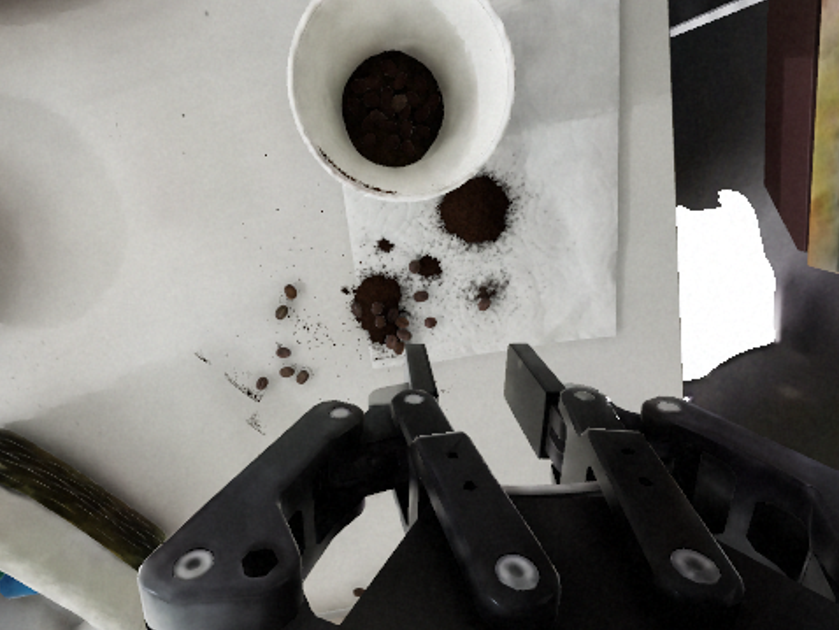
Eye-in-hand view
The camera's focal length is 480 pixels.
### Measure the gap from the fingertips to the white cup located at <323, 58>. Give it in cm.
around 15.3 cm

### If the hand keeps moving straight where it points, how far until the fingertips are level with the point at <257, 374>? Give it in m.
around 0.167 m

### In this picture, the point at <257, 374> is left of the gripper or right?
left

